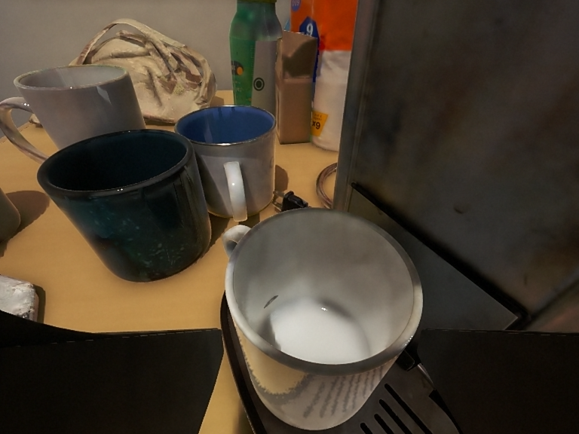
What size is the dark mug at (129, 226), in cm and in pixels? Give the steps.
Actual size ≈ 13.0 cm
Endpoints: (108, 133), (142, 282)
Apparent size = √((142 - 108)² + (282 - 133)²) = 153 px
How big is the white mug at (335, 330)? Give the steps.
Actual size ≈ 9.1 cm
Endpoints: (298, 208), (359, 409)
Apparent size = √((359 - 298)² + (409 - 208)²) = 210 px
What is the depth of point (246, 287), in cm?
12.8
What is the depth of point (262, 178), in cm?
26.4
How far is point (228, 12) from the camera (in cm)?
54.2
